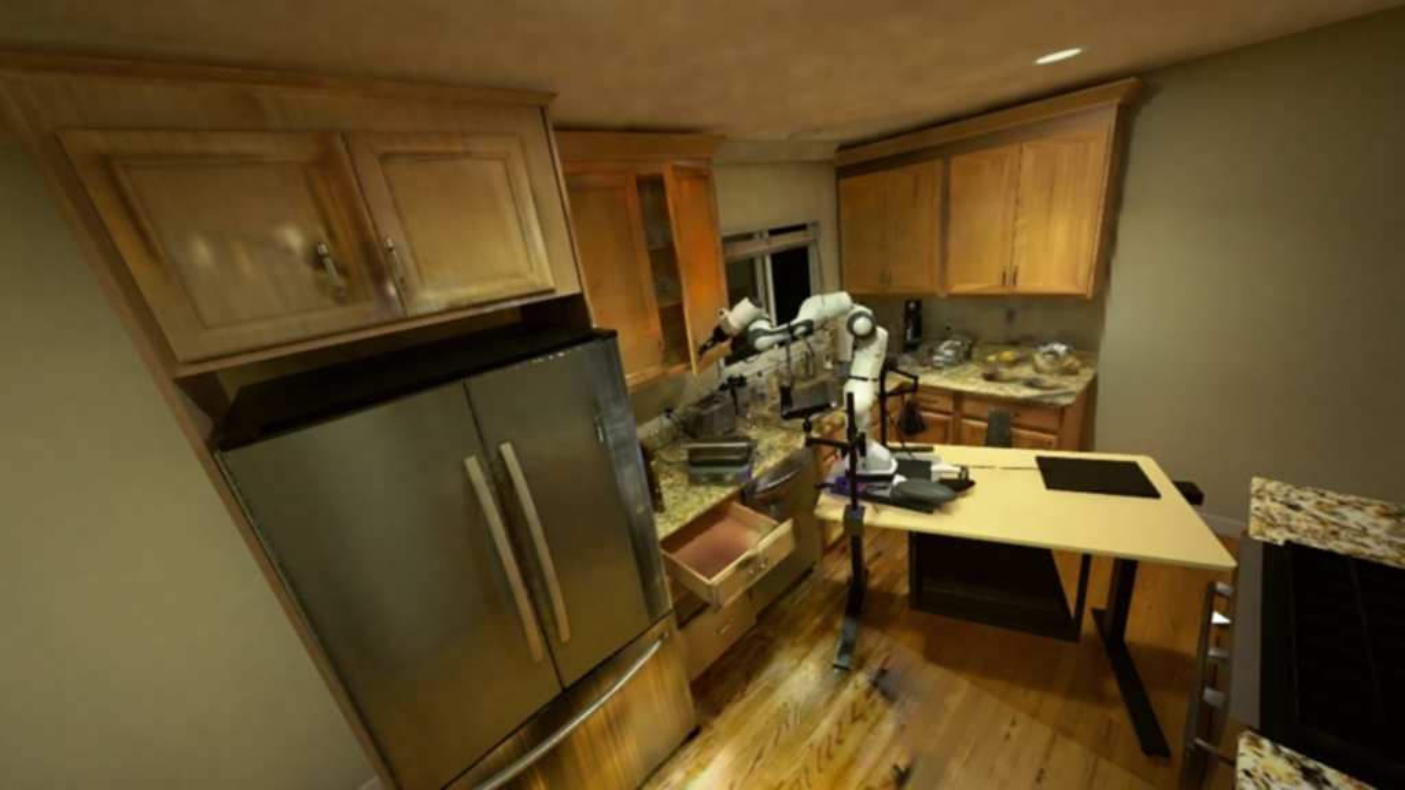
Input: Would the refrigerator door at [575, 558] make it through a 0.64 meters-wide passage?
[A] No
[B] Yes
Output: B
Input: What is the distance between the silver toaster at [715, 413] and the refrigerator door at [575, 558], measured point to point?
[A] 2.67 meters
[B] 0.57 meters
[C] 5.77 meters
[D] 1.24 meters
Output: D
